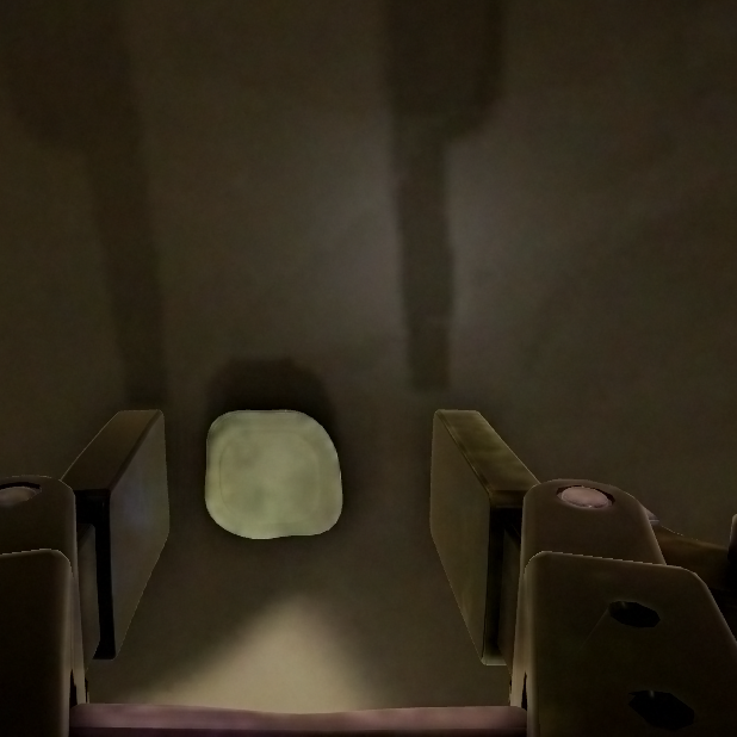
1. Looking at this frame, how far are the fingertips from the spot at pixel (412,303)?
3.5 centimeters
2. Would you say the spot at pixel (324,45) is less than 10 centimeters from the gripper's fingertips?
yes
